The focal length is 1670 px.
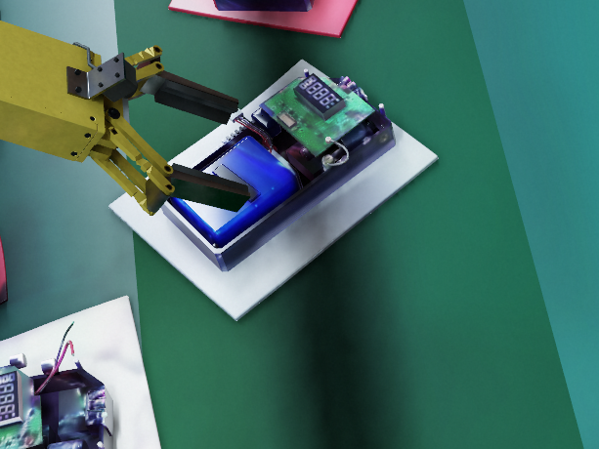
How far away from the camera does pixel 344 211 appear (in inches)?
57.47

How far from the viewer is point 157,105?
1.589 meters

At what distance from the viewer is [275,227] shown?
4.762 ft

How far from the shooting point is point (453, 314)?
54.26 inches

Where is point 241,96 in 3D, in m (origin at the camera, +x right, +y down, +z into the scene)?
(-0.054, -0.121, 1.574)

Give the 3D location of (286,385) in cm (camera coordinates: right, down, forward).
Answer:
(-1.0, 13.2, 137.0)

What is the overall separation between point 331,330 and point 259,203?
133mm

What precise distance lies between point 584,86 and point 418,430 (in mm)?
373

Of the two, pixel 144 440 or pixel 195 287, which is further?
pixel 195 287

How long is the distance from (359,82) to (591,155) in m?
0.235

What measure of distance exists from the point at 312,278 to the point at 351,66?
0.242m

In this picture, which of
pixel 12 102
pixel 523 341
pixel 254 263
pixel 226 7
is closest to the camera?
pixel 12 102

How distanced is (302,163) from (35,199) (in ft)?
0.856

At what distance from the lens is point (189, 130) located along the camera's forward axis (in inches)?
61.48

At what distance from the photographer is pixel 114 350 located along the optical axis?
55.91 inches

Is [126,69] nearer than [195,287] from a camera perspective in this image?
Yes

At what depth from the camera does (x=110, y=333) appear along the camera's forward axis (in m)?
1.432

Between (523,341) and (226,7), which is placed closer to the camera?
(523,341)

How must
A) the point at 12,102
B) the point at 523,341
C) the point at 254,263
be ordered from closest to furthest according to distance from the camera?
the point at 12,102
the point at 523,341
the point at 254,263

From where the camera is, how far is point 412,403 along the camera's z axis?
133.5cm

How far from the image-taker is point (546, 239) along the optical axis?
140.5 cm

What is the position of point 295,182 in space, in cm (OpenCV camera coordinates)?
(-0.3, -3.7, 145.4)

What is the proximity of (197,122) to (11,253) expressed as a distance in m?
0.213
